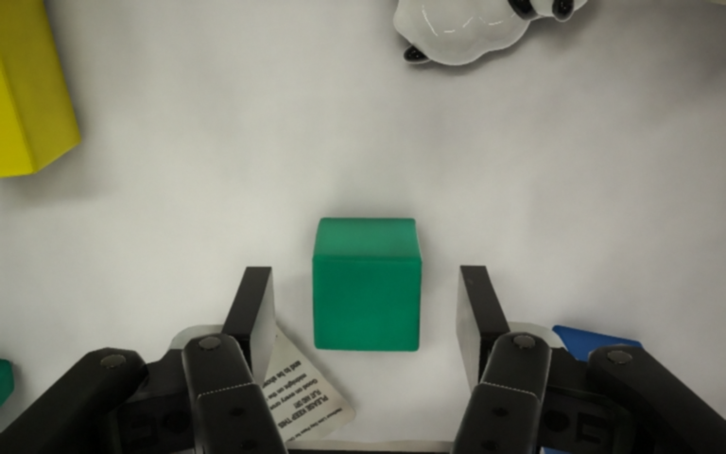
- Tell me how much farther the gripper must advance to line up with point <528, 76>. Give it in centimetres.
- Roughly 2.2 cm.
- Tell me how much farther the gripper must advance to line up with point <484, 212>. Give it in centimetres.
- Roughly 2.3 cm.
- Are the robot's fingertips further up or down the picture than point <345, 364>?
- In the picture, the robot's fingertips appear further up.
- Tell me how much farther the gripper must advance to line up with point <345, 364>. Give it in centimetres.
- Roughly 2.3 cm.
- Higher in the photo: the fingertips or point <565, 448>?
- The fingertips are higher in the photo.
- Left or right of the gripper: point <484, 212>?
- Right, I think.
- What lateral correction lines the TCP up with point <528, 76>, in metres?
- It comes to 0.045 m right.
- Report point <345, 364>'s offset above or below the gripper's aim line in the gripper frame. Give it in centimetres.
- You'd move 3.8 cm down.
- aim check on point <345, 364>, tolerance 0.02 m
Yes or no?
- No
